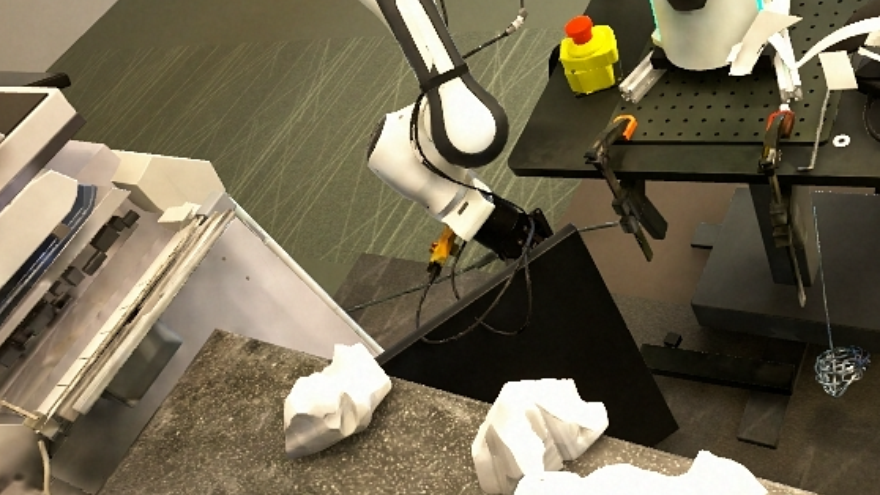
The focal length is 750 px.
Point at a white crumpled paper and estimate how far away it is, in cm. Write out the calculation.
Position in the image: (355, 391)
Opposite edges: (285, 446), (376, 362)
Span in pixels = sqrt((376 - 285)**2 + (446 - 362)**2) = 124 px
Physical span ~ 12.0 cm
Depth = focal length * physical span / span in pixels = 750 * 12.0 / 124 = 72.6 cm
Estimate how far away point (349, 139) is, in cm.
272.3
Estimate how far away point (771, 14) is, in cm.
91.4
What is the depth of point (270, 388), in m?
0.832
